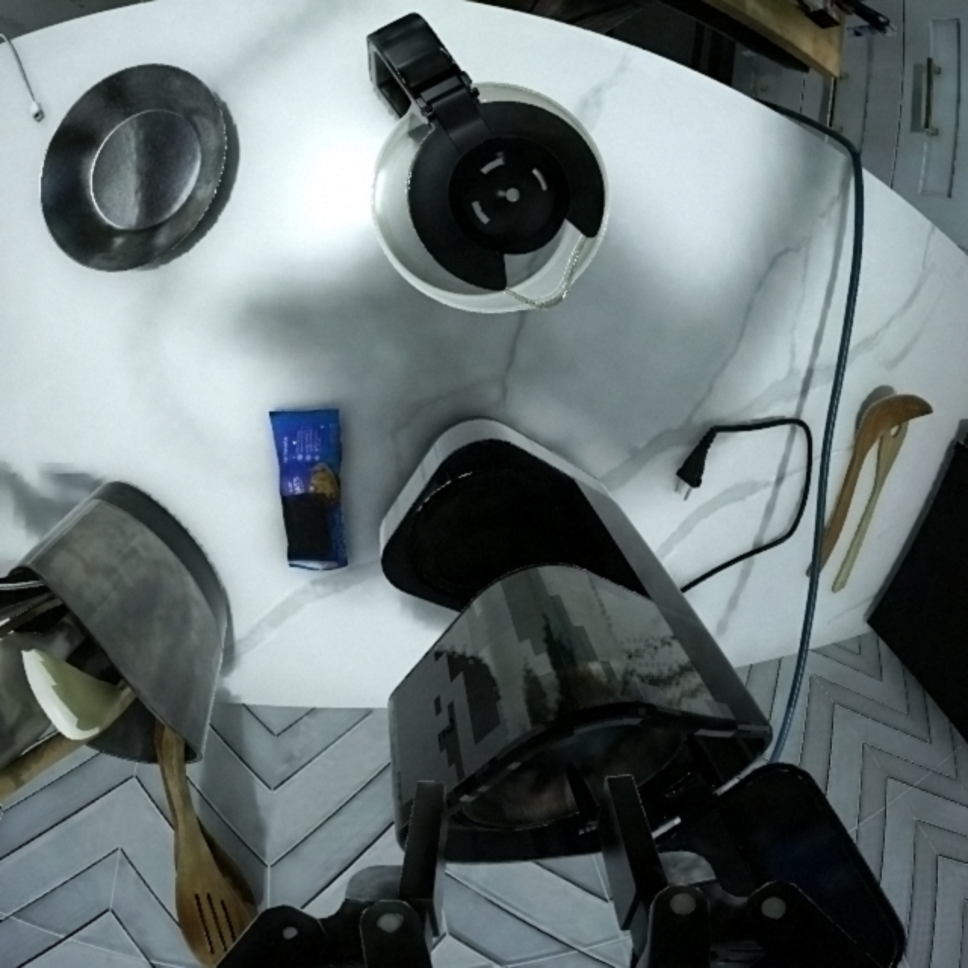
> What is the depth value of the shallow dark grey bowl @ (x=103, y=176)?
~21.4 cm
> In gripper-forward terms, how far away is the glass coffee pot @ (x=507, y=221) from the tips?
~13.3 cm
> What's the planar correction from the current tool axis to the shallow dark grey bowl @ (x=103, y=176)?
25.8 cm left, 25.4 cm up
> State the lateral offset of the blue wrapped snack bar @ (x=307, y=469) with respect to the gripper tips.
13.6 cm left
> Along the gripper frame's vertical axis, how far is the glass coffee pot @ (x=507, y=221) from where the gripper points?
17.7 cm up
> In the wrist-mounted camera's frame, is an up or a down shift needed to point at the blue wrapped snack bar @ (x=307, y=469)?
Up
